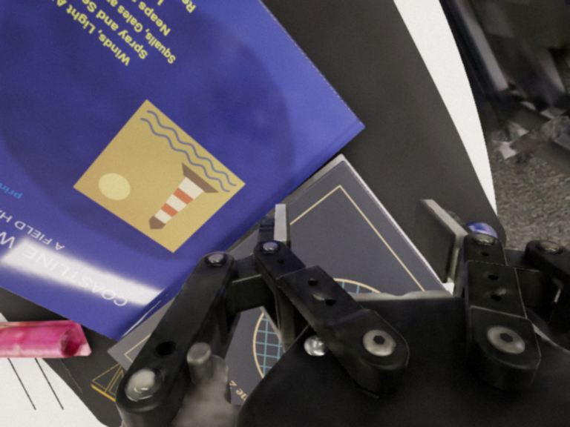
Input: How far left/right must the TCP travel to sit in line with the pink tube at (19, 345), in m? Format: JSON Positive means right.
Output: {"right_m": -0.269}
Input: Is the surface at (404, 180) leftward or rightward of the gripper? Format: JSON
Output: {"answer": "right"}
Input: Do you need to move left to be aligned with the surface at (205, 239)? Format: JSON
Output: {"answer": true}
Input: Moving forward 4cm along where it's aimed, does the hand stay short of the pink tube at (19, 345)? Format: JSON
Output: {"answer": true}
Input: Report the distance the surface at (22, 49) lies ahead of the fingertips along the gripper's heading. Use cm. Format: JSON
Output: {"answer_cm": 3.9}
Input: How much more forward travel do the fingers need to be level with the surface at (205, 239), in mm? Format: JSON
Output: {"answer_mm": 60}
